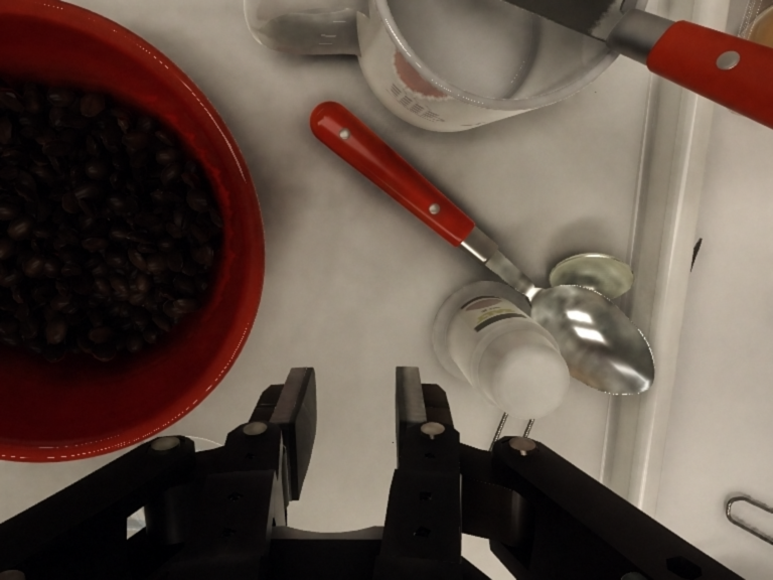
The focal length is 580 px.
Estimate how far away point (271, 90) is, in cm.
24.8
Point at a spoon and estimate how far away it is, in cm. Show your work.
Position in the image: (563, 311)
Endpoints: (340, 103), (646, 390)
Span in pixels = √((646 - 340)² + (390 - 103)²) = 420 px
Actual span ≈ 18.8 cm
Depth = focal length × actual span / span in pixels = 580 × 18.8 / 420 = 26.0 cm
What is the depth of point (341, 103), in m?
0.252
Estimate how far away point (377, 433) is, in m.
0.284
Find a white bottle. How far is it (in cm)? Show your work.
Position in the image: (493, 349)
Endpoints: (471, 384), (534, 320)
Span in pixels = √((534 - 471)² + (384 - 320)²) = 90 px
Actual span ≈ 3.5 cm
Depth = focal length × actual span / span in pixels = 580 × 3.5 / 90 = 22.6 cm
